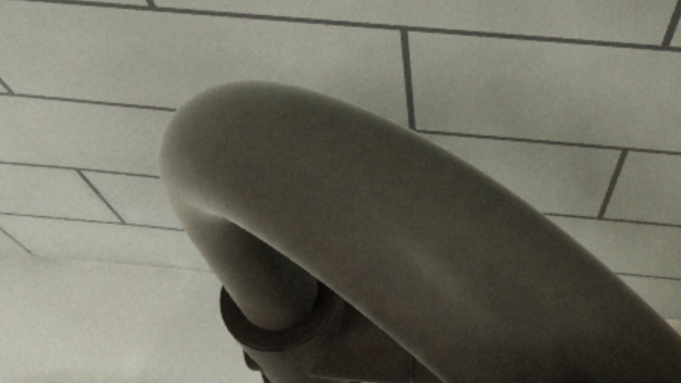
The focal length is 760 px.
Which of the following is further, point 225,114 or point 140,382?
point 140,382

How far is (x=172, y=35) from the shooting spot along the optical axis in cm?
16.0

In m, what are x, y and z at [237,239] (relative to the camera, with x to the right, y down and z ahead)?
(-0.019, 0.009, 0.152)

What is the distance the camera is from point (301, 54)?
15.8 centimetres

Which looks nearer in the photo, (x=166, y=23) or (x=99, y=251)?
(x=166, y=23)

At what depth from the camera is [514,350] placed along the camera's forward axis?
0.072 metres

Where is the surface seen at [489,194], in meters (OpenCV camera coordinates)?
(0.016, 0.000, 0.079)

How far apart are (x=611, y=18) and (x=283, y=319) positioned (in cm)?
11.4

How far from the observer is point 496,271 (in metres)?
0.073

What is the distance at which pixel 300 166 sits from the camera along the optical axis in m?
0.086

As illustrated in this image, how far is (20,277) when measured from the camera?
0.981ft

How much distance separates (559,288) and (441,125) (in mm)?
103

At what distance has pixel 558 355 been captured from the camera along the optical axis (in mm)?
71

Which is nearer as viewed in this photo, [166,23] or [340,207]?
[340,207]

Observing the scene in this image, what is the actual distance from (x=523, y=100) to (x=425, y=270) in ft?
0.300

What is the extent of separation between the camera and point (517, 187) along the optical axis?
19.2 centimetres

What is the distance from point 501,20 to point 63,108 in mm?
115
